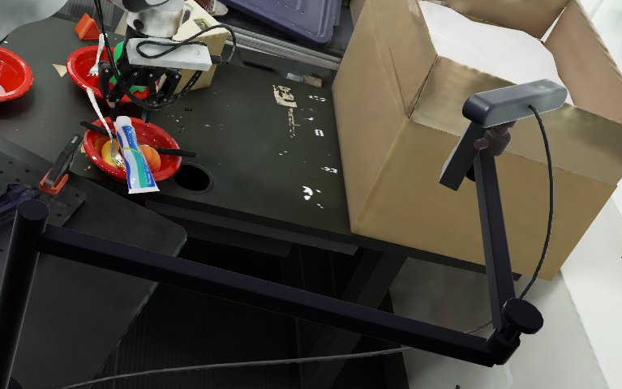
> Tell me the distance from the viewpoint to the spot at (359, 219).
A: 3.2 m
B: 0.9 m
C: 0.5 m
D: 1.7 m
D: 1.7 m
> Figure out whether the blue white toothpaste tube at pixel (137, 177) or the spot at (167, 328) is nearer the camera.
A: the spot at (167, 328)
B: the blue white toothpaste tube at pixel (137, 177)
B: the blue white toothpaste tube at pixel (137, 177)
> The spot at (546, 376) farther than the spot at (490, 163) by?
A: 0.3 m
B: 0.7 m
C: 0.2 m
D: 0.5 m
B: 0.7 m
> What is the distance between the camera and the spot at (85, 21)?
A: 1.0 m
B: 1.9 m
B: 1.9 m
